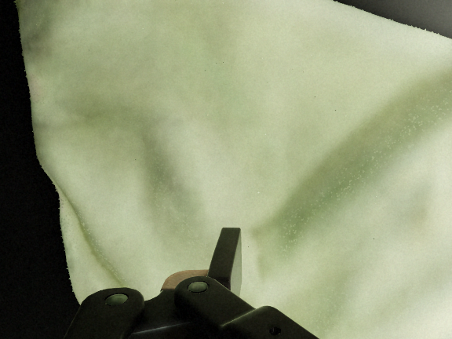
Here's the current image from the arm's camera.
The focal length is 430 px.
Considering the point at 324,319 and the point at 82,27, the one nearest the gripper tips turns out to be the point at 324,319.
